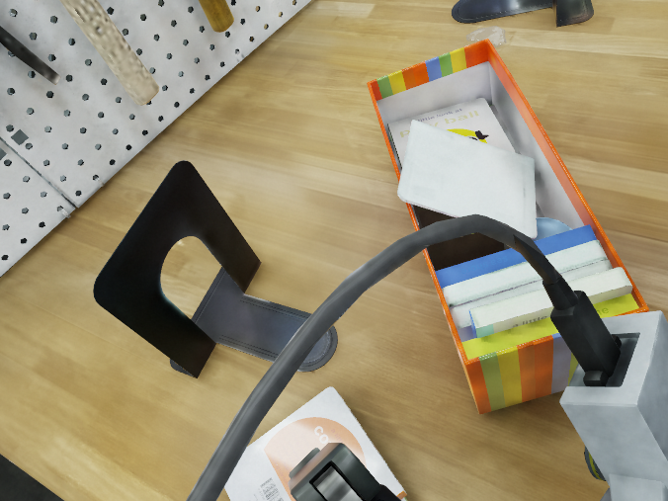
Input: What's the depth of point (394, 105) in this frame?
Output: About 50.3 cm.
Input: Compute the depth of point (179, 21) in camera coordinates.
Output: The camera is 63.8 cm from point (179, 21).
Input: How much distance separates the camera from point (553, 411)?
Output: Its depth is about 38.5 cm.
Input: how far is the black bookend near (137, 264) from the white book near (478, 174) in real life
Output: roughly 25.0 cm
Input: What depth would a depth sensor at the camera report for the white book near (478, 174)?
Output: Roughly 41.7 cm from the viewpoint.
